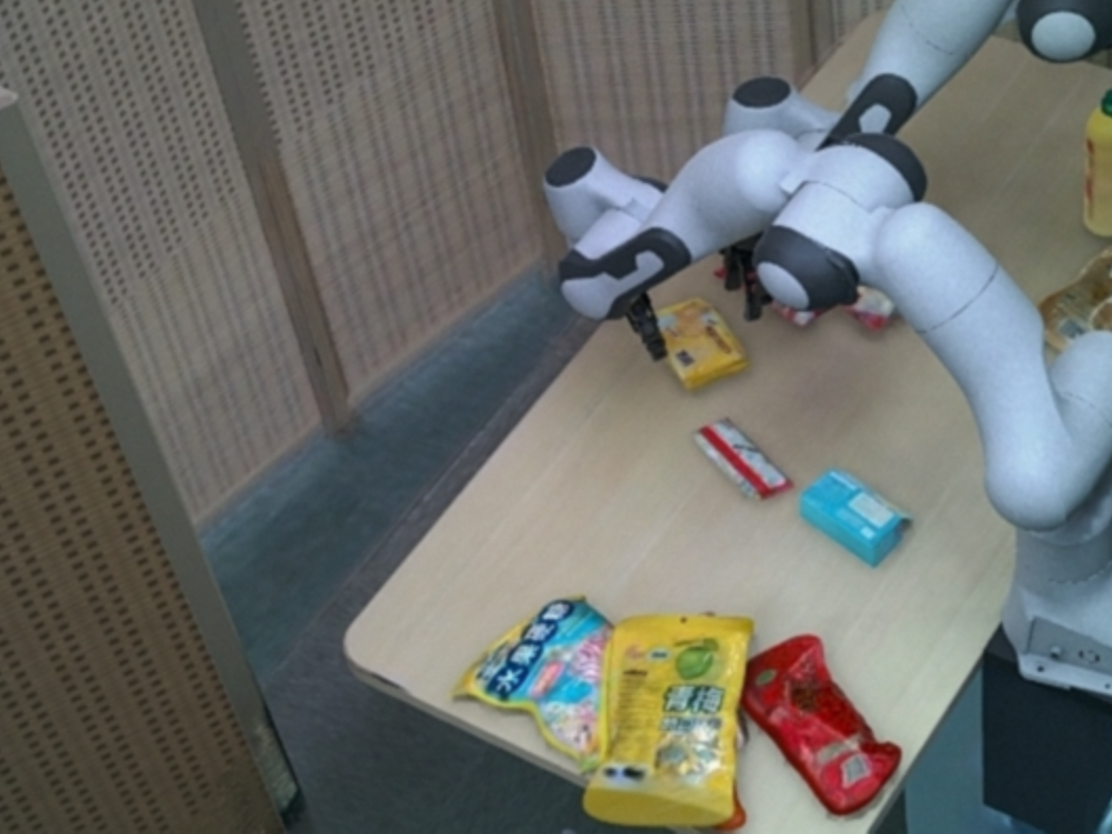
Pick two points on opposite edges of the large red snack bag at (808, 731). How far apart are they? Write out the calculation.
Actual size ≈ 9.7 cm
Edges: (781, 751), (850, 701)
Size in the image = √((850 − 781)² + (751 − 701)²) = 85 px
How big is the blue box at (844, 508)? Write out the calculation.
Actual size ≈ 12.7 cm
Edges: (813, 485), (896, 545)
Size in the image = √((896 − 813)² + (545 − 485)²) = 102 px
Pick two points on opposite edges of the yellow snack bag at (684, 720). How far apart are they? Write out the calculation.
Actual size ≈ 15.0 cm
Edges: (606, 713), (736, 726)
Size in the image = √((736 − 606)² + (726 − 713)²) = 131 px
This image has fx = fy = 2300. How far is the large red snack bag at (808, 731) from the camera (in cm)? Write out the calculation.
Distance from the camera = focal length × actual size / size in the image = 2300 × 9.7 / 85 = 262.5 cm
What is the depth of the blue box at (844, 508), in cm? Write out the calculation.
Distance from the camera = focal length × actual size / size in the image = 2300 × 12.7 / 102 = 286.4 cm
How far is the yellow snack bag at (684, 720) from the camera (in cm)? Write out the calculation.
Distance from the camera = focal length × actual size / size in the image = 2300 × 15.0 / 131 = 263.4 cm
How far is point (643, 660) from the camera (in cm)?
265.8
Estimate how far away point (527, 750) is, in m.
2.661
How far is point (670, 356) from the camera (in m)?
3.029
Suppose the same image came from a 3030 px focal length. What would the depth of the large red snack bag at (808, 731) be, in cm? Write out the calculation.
Distance from the camera = focal length × actual size / size in the image = 3030 × 9.7 / 85 = 345.8 cm
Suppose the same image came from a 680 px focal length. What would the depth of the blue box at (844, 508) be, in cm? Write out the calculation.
Distance from the camera = focal length × actual size / size in the image = 680 × 12.7 / 102 = 84.7 cm
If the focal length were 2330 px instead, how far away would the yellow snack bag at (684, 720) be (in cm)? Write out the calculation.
Distance from the camera = focal length × actual size / size in the image = 2330 × 15.0 / 131 = 266.8 cm
